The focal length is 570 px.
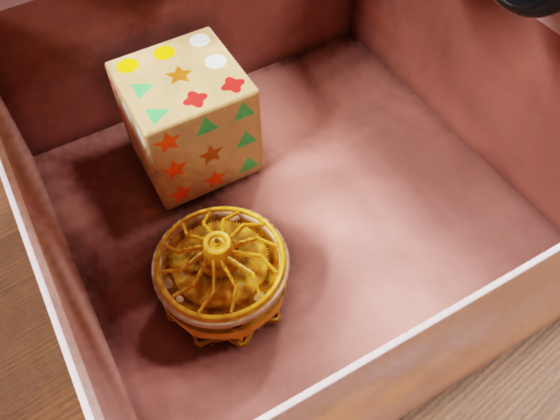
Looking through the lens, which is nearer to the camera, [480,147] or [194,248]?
[194,248]

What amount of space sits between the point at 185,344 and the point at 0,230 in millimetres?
103

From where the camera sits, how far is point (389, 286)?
23.1 cm

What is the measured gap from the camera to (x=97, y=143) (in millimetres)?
277

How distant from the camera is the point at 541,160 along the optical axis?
23.7 cm

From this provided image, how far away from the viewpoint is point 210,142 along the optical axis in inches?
9.18

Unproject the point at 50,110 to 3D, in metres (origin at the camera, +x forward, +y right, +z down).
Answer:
(0.259, -0.105, -0.046)

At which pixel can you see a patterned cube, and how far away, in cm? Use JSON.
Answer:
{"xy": [190, 79], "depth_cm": 23.0}

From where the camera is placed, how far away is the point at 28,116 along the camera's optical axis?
0.255m

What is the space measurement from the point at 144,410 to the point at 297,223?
3.80 inches

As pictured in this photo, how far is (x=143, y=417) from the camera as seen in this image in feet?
0.665

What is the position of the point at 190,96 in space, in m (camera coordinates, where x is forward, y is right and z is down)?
(0.224, -0.035, -0.045)

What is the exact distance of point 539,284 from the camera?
0.508 ft

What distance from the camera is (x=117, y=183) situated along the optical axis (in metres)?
0.263

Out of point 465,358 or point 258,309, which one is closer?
point 465,358

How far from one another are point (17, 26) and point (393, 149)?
17.2 cm

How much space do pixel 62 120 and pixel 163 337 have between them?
0.117 m

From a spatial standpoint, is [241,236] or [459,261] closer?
[241,236]

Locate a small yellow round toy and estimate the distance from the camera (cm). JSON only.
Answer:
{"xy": [210, 286], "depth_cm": 20.5}
